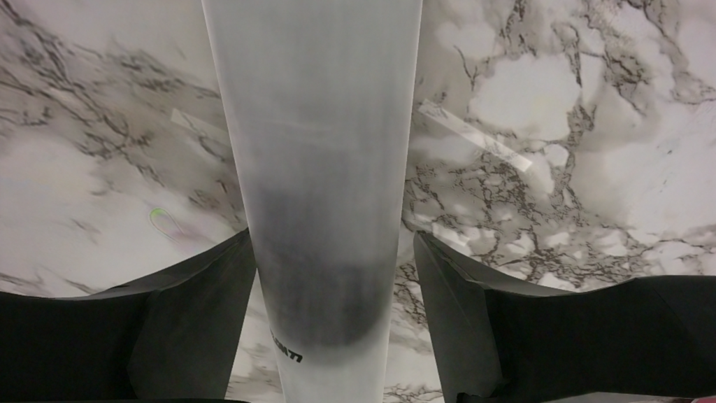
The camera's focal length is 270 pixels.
[request] Measured only along the gripper's pointing direction, how far away from the fingertips is the spot at (689, 103)? Roughly is fine. Tell me briefly.
[reply] Still 5 centimeters.
[request] The spot at (410, 147) is on the left or the right of the end effector? Answer in a sentence.
[reply] It's right for the spot at (410, 147).
[request] Along the tool's pointing axis, how far past the tip is the spot at (410, 147)? Roughly is fine. Tell me briefly.
[reply] About 3 centimeters.
[request] What distance along the pointing axis separates the jaws from the spot at (627, 152)? Roughly is fine. Tell me briefly.
[reply] 4 centimeters.
[request] can u tell if the spot at (689, 103) is left or right of gripper
Tell me briefly.
[reply] The spot at (689, 103)? right.
